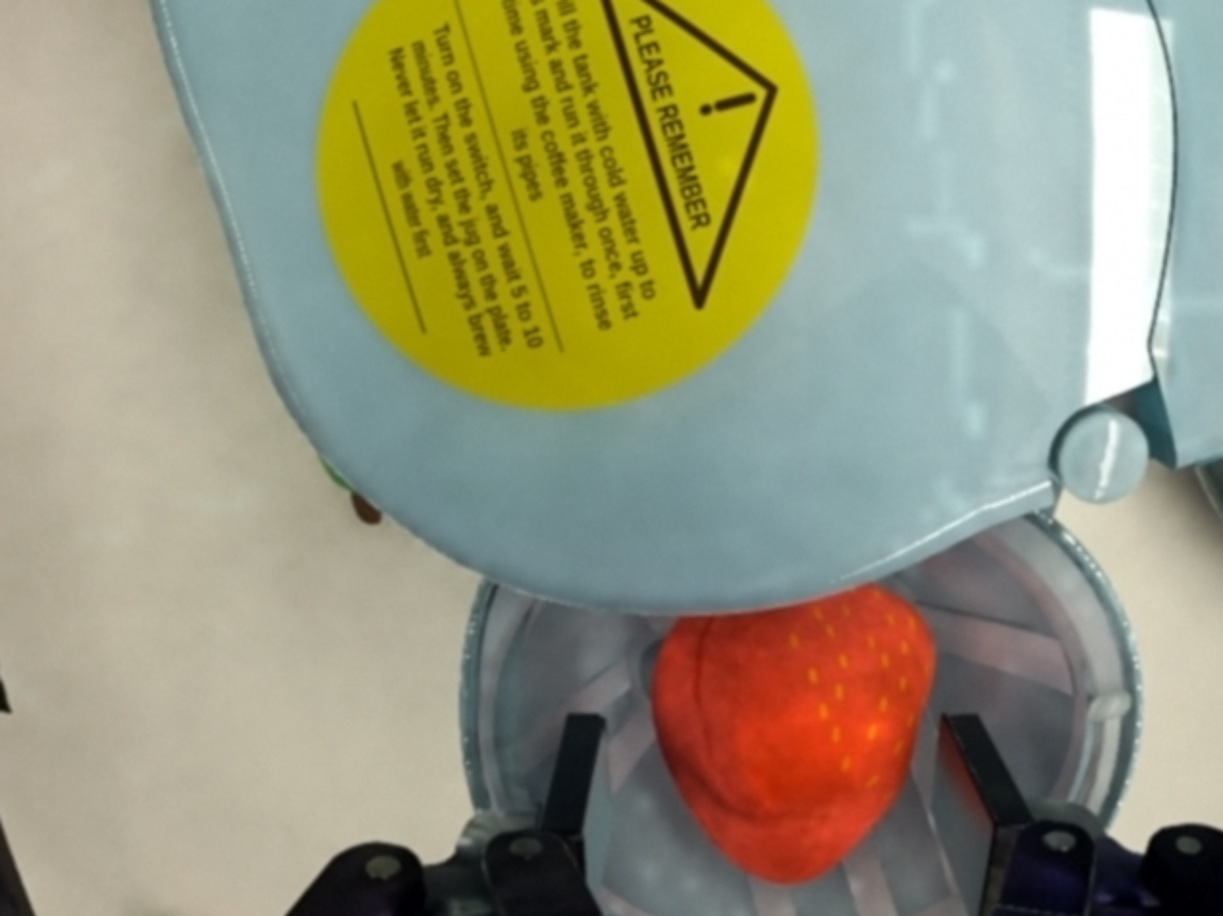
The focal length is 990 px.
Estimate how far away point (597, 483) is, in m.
0.13
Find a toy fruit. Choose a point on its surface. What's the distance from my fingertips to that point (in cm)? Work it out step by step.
Where the fingertips would meet: pixel (774, 752), depth ~ 17.2 cm
Toy fruit: pixel (805, 714), depth ~ 15.1 cm
Forward = object depth - fingertip depth = 15.1 - 17.2 = -2.1 cm
Right of the fingertips ~ 0.4 cm
Down from the fingertips ~ -1.5 cm
Distance = sqrt(forward**2 + right**2 + down**2) = sqrt((-2.1)**2 + 0.4**2 + (-1.5)**2) = 2.6 cm
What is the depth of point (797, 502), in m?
0.13
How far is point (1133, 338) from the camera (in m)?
0.12
